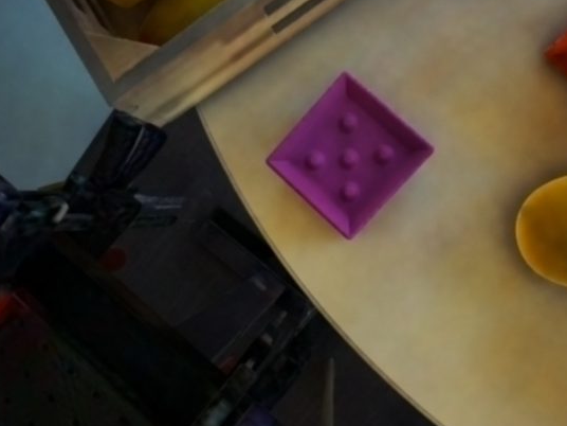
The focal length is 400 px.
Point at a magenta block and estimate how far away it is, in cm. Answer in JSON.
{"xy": [370, 160], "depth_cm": 18.0}
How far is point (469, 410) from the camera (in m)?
0.221
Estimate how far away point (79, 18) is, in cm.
20.2
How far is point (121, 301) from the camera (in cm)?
28.9
